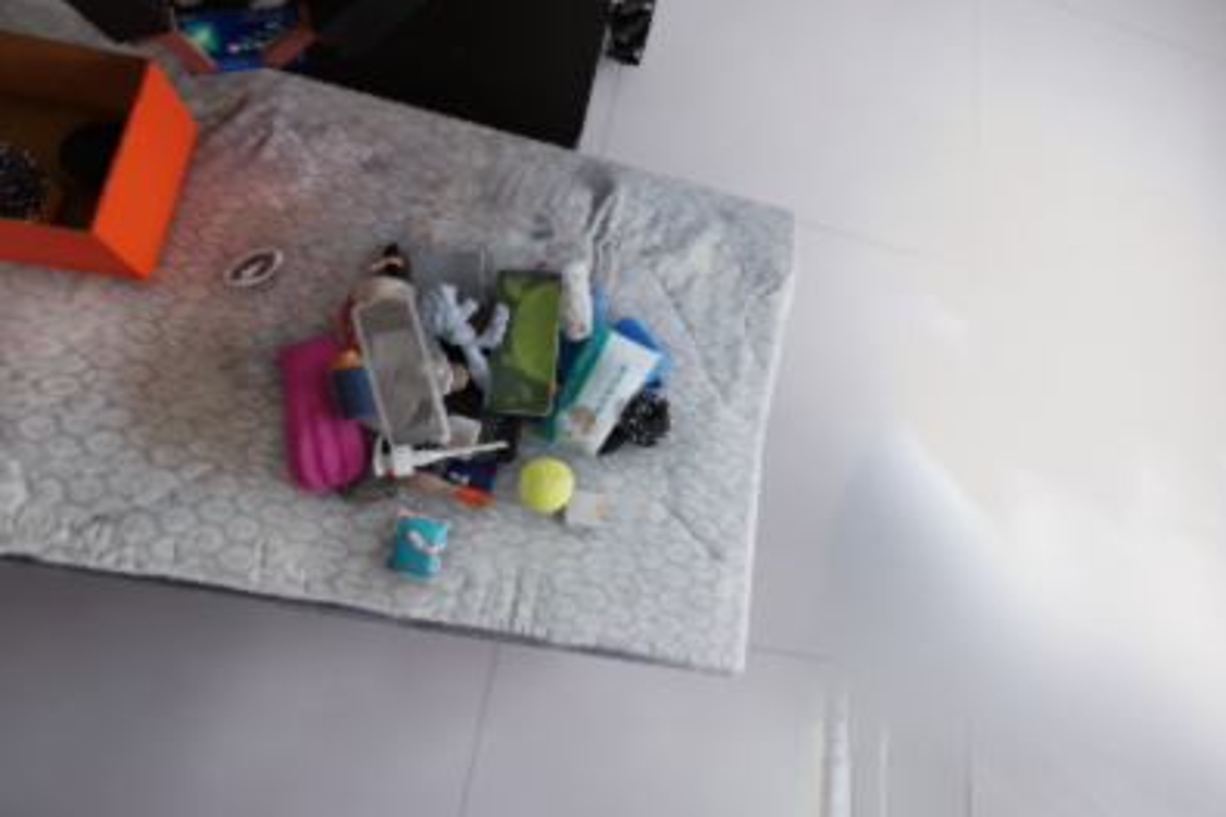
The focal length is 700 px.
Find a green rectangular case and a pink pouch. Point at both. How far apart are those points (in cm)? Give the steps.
Green rectangular case: at (529, 321), depth ≈ 73.5 cm
Pink pouch: at (339, 461), depth ≈ 68.7 cm
Offset across the image ≈ 22.6 cm
Depth offset = 73.5 - 68.7 = 4.8 cm
Distance = sqrt(offset across the image^2 + depth offset^2) = sqrt(22.6^2 + 4.8^2) = 23.1 cm
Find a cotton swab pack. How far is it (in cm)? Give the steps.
Location: (575, 424)
Opposite edges: (571, 447), (626, 338)
Apparent size = sqrt((626 - 571)^2 + (447 - 338)^2) = 122 px
True size ≈ 12.9 cm
Distance from the camera = focal length * true size / apparent size = 700 * 12.9 / 122 = 74.0 cm
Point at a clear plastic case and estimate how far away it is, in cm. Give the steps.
Location: (405, 374)
Opposite edges: (379, 295), (421, 443)
Apparent size = sqrt((421 - 379)^2 + (443 - 295)^2) = 154 px
True size ≈ 15.4 cm
Distance from the camera = focal length * true size / apparent size = 700 * 15.4 / 154 = 70.0 cm
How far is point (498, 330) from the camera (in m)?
0.716
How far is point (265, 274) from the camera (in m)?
0.723
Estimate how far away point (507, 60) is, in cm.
98.9
